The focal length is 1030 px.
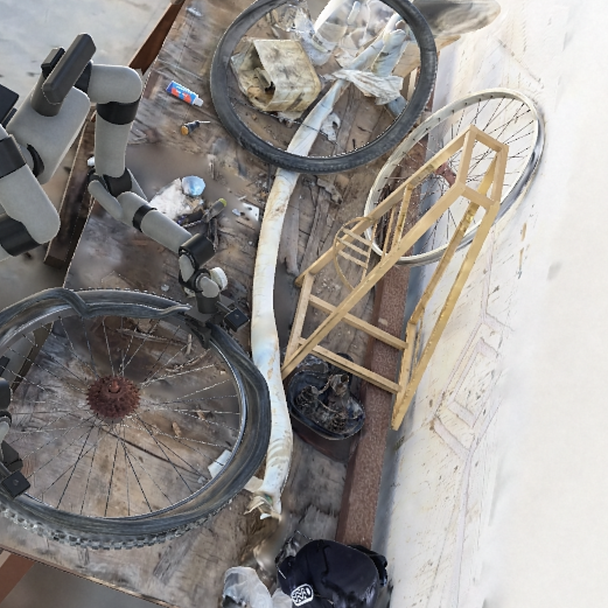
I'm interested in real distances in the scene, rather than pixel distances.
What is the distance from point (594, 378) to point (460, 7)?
1577 millimetres

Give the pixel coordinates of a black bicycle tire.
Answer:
[266, 413]

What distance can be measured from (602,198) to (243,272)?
3.175ft

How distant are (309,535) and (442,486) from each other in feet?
1.112

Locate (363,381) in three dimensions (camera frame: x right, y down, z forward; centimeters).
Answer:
(15.9, 20.6, 275.3)

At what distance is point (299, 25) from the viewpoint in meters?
3.255

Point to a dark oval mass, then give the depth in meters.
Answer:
(313, 396), 2.556 meters

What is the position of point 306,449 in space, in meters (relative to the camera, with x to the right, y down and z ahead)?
(0.006, 0.366, 2.585)

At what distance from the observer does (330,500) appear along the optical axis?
2544 mm

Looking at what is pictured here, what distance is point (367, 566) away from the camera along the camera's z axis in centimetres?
235.0

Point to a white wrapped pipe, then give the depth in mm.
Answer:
[266,498], 2324 mm

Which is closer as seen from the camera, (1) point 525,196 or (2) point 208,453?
(2) point 208,453

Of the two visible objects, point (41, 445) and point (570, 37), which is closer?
point (41, 445)

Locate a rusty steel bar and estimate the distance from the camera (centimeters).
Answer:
(360,484), 254.8 centimeters

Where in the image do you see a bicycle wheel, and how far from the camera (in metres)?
(110, 402), 2.183 metres

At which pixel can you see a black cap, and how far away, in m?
(358, 594), 2.318 m

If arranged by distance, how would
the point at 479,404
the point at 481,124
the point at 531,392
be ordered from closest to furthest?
the point at 531,392 → the point at 479,404 → the point at 481,124

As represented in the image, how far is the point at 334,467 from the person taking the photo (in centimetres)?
259.8

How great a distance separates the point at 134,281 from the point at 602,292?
114.3 centimetres

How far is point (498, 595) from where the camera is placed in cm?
201.8

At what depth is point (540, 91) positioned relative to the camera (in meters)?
2.888

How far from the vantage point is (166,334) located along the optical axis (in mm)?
2564

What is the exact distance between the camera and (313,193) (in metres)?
3.049
